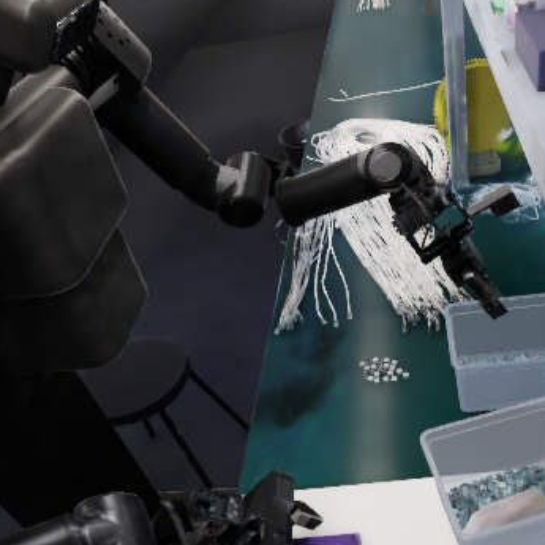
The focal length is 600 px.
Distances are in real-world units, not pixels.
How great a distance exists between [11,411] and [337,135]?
135.7 centimetres

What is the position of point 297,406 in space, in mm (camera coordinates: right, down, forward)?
(47, 245, 1080)

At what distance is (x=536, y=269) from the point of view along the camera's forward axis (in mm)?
1225

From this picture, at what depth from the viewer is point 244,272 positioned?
2.830m

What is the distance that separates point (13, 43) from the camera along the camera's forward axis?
0.592 metres

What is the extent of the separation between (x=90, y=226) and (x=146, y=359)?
1.012 metres

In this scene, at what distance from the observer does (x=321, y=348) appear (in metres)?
1.192

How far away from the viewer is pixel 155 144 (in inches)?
37.60

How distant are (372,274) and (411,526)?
62.6 cm

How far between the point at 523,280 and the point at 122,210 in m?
0.810

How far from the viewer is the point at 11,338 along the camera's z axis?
0.801 m

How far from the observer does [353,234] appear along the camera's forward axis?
4.900ft

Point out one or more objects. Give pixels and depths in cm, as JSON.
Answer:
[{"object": "stool", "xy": [122, 398], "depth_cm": 160.3}]

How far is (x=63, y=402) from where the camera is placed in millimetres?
1017

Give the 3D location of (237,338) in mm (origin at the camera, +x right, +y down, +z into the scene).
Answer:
(-132, 273, 2449)
